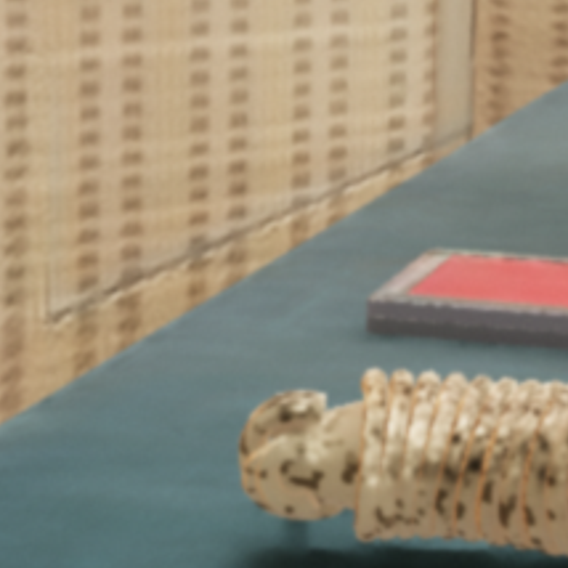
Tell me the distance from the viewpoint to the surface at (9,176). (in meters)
1.24
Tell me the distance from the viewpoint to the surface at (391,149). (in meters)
1.41
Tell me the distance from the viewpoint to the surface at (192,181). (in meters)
1.32
